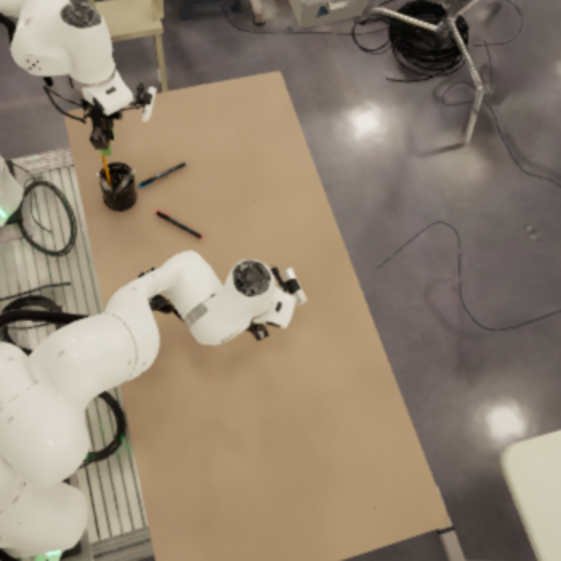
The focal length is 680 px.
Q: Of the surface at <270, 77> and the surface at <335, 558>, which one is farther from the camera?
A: the surface at <270, 77>
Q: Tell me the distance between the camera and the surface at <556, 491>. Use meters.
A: 1.54 m
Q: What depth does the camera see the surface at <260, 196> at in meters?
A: 1.70 m
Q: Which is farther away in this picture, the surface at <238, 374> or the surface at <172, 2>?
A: the surface at <172, 2>
